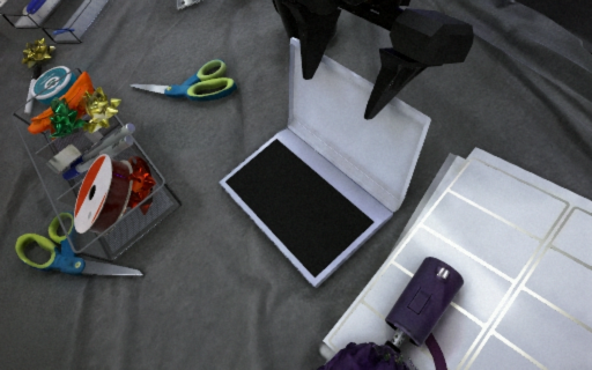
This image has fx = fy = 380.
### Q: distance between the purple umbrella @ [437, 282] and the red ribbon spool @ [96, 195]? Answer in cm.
38.5

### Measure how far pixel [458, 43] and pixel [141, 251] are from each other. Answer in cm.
41.5

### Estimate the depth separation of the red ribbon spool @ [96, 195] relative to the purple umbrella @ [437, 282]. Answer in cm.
11.4

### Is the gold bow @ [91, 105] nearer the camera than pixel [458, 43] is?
nope

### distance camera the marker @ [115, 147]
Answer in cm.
50.2

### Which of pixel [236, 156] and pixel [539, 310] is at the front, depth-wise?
pixel [539, 310]

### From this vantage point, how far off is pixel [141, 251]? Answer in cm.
48.1

